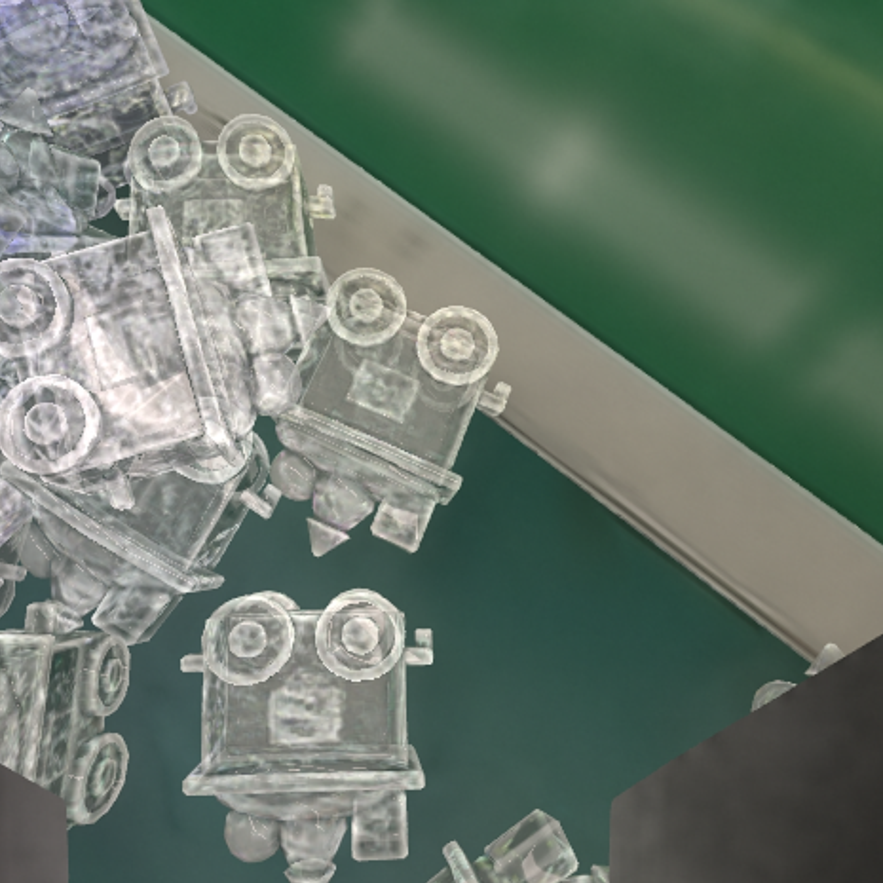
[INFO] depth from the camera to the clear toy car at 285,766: 15.5 centimeters
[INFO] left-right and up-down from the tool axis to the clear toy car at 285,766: left 1.5 centimeters and down 3.1 centimeters
